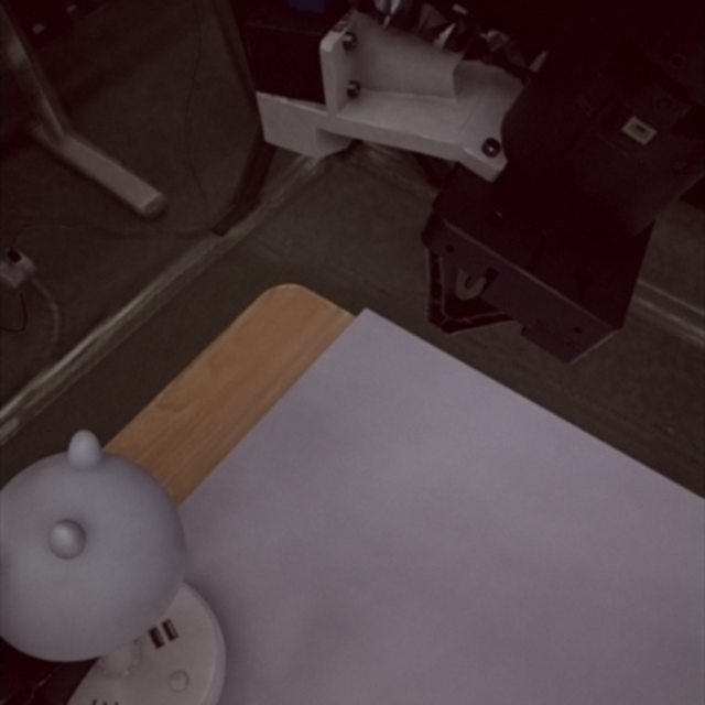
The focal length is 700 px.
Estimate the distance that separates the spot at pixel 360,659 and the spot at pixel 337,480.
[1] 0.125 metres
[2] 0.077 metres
[1] 0.125 metres
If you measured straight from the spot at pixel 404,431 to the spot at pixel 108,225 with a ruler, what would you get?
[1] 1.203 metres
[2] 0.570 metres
[1] 1.203 metres
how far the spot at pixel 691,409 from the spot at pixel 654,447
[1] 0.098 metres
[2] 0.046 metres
[1] 0.098 metres
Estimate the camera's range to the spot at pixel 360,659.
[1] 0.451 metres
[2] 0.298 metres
[1] 0.451 metres
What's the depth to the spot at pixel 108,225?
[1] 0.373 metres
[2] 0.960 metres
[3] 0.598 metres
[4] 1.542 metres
[4] 1.542 metres
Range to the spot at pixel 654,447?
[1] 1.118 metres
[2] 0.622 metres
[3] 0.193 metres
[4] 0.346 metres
[1] 1.118 metres
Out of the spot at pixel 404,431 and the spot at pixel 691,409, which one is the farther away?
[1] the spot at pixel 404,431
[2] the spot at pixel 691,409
[2] the spot at pixel 691,409
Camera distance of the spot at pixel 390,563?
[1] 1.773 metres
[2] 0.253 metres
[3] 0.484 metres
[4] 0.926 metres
[3] 0.484 metres
